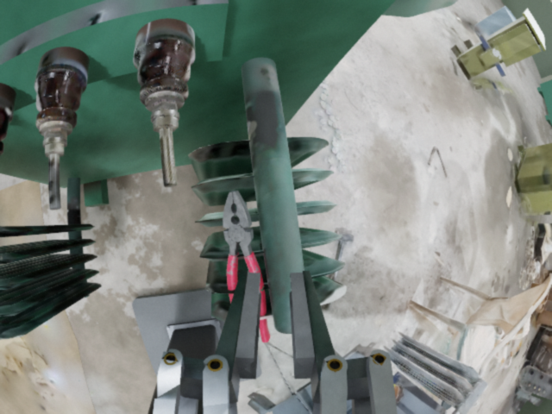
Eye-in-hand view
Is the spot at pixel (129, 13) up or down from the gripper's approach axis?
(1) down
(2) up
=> (2) up
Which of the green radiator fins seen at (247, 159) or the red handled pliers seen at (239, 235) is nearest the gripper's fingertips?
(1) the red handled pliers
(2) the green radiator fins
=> (1) the red handled pliers
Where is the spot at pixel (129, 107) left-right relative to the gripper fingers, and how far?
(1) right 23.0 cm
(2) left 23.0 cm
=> (2) left 23.0 cm
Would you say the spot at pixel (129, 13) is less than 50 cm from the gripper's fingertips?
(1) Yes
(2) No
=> (1) Yes
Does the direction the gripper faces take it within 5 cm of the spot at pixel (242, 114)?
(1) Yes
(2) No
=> (2) No
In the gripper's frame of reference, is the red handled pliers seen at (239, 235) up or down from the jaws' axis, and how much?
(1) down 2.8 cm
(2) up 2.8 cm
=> (1) down 2.8 cm
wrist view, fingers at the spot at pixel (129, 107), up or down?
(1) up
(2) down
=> (1) up
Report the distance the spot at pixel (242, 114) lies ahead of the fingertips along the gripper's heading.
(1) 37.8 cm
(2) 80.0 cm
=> (1) 37.8 cm
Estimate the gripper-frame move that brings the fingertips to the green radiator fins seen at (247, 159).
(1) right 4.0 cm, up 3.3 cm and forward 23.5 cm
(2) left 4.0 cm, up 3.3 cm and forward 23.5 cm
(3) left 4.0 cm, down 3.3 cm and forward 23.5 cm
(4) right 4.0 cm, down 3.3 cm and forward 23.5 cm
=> (2) left 4.0 cm, up 3.3 cm and forward 23.5 cm
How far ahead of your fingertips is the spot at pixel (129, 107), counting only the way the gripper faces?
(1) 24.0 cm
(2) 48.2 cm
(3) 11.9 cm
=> (1) 24.0 cm
